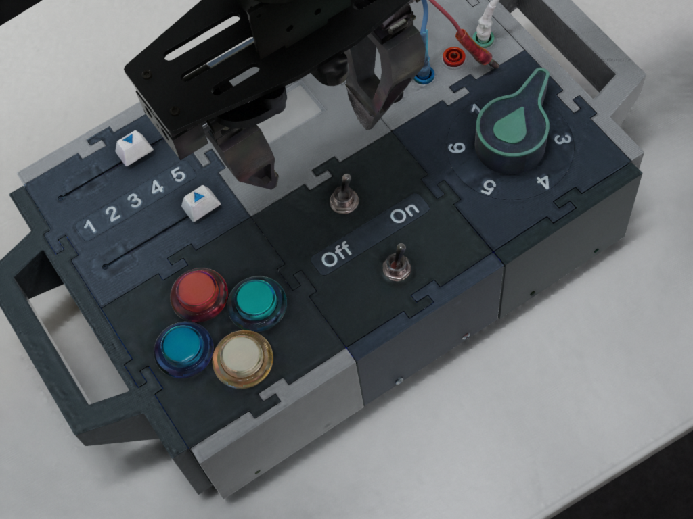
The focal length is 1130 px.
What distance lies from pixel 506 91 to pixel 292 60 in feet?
0.748

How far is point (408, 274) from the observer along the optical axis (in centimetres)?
63.3

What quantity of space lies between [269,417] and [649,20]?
0.415 m

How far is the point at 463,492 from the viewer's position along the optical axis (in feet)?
2.177

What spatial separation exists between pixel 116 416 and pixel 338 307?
0.134 meters

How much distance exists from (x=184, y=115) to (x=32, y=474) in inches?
12.01

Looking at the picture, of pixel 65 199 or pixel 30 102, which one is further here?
pixel 30 102

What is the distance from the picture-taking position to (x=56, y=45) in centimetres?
83.4

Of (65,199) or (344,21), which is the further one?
(65,199)

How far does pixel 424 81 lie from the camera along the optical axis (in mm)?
689

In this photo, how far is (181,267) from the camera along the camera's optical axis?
0.647 meters

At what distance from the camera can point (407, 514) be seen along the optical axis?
660mm

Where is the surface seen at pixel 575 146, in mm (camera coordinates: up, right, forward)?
(66, 134, 664)

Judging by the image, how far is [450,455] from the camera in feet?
2.211

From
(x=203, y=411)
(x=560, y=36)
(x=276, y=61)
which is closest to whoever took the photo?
(x=276, y=61)

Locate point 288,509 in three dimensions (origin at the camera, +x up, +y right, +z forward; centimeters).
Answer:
(-14.7, -3.4, 66.6)

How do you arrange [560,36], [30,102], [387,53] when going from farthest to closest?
[30,102] > [560,36] > [387,53]

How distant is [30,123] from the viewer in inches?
31.67

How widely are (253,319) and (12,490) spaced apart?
193 mm

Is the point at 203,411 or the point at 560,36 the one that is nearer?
the point at 203,411

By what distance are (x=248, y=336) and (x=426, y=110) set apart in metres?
0.180

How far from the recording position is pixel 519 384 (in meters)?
0.691

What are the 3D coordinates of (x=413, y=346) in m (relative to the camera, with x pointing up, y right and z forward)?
(-0.050, 0.039, 0.649)
